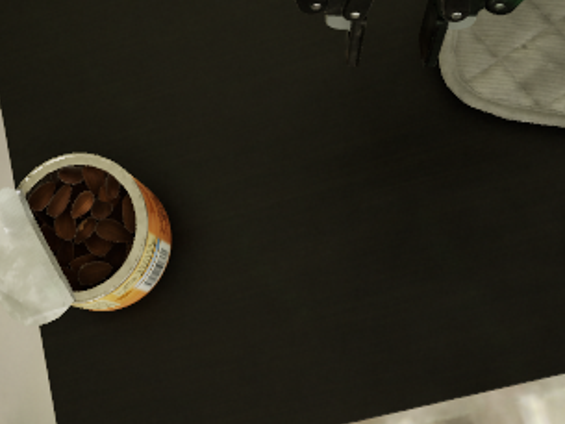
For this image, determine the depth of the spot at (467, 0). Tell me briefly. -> Somewhere near 410 millimeters.
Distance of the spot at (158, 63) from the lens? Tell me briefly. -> I'd say 564 millimeters.
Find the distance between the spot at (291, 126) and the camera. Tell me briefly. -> It's about 547 millimeters away.
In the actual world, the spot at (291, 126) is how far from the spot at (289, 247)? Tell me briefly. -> 74 millimeters or so.
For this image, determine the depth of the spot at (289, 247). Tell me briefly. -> It's roughly 535 millimeters from the lens.
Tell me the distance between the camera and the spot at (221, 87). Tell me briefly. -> Its depth is about 556 millimeters.
